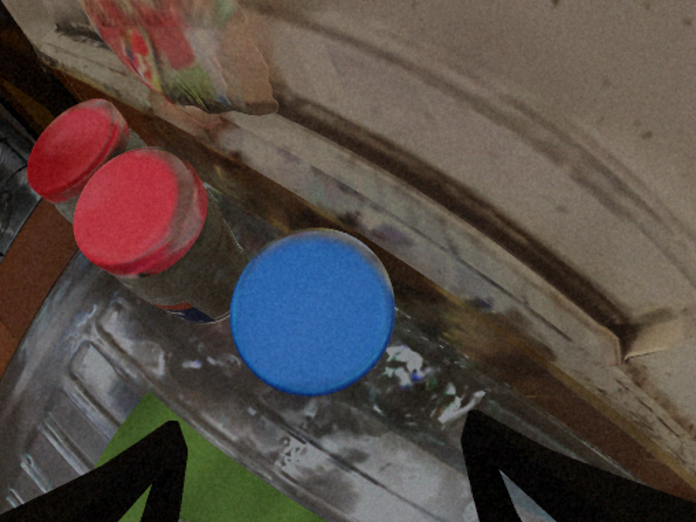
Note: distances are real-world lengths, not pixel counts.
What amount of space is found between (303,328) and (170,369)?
0.194m

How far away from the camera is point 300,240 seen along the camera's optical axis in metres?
0.154

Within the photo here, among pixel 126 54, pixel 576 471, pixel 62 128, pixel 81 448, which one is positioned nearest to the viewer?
pixel 576 471

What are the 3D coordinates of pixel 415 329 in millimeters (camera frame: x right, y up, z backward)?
(49, -49, -261)

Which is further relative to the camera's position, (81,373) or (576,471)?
(81,373)

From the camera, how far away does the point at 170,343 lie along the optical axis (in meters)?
0.278

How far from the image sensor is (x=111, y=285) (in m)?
0.288

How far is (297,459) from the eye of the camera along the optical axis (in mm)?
257

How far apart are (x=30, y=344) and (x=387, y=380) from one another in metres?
0.338

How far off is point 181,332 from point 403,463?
211 millimetres

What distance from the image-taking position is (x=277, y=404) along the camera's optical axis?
10.54 inches

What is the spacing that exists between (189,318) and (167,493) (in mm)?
170

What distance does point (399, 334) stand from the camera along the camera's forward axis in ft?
0.927

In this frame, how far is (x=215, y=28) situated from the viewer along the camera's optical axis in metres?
0.112

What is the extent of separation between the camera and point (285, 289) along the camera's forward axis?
5.76 inches

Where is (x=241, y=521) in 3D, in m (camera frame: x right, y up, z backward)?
(-0.082, -0.203, -0.229)

